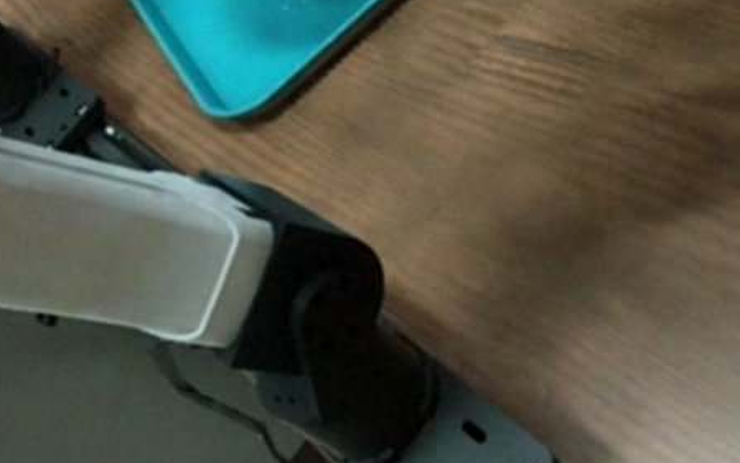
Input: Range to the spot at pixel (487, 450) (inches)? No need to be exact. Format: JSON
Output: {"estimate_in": 20}
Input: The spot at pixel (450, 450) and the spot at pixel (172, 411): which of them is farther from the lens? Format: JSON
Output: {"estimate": "spot at pixel (172, 411)"}
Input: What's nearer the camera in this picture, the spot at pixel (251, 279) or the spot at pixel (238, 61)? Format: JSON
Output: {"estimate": "spot at pixel (251, 279)"}
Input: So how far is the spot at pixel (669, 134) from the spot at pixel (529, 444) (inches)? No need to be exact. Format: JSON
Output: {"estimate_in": 8}
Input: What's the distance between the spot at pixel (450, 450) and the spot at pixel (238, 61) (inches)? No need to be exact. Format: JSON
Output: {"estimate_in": 16}
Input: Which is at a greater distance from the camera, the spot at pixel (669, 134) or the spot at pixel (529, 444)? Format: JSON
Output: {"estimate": "spot at pixel (669, 134)"}
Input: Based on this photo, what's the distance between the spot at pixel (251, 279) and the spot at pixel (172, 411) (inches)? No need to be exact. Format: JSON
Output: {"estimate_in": 27}
